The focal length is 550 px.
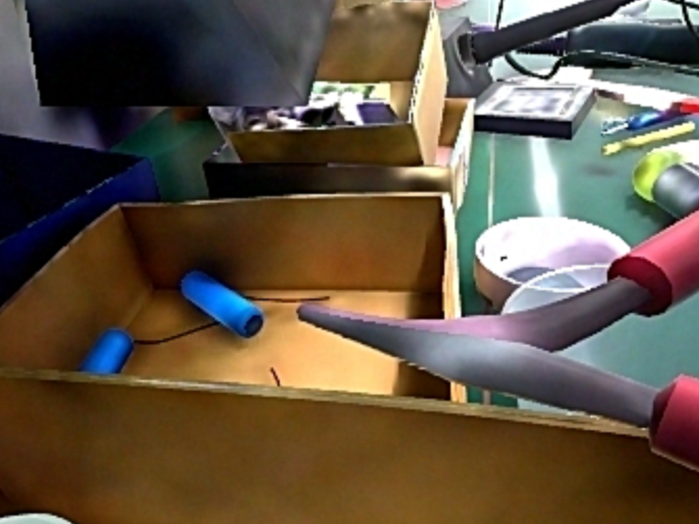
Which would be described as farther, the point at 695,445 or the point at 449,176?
the point at 449,176

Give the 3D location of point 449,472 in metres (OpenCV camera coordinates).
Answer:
(0.023, 0.051, 0.134)

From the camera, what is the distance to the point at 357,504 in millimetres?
145

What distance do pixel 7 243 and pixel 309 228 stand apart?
143 millimetres

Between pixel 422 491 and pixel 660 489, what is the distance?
5.1 centimetres

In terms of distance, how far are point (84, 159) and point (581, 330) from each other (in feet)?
1.04

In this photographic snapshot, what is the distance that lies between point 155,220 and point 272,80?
10.1cm

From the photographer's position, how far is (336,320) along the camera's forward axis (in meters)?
0.12

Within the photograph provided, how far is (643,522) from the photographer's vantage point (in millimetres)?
133

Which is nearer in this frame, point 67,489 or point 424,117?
point 67,489

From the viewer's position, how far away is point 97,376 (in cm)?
13.8

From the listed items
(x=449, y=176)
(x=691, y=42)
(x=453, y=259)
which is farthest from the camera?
(x=691, y=42)

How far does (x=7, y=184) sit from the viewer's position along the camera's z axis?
35.7 cm

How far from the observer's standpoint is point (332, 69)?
17.69 inches

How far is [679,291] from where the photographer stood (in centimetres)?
11.4

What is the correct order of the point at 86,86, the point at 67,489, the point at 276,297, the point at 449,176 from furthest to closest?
the point at 449,176 → the point at 276,297 → the point at 86,86 → the point at 67,489

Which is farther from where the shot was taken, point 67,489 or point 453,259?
point 453,259

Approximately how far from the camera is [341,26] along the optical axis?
0.43m

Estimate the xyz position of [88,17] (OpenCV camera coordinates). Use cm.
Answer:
(-11.1, -10.3, 22.6)

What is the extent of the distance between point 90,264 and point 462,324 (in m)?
0.20

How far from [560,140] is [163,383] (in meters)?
0.39

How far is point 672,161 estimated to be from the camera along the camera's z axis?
1.102ft

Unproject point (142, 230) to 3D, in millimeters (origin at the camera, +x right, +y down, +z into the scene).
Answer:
(-109, -16, 277)
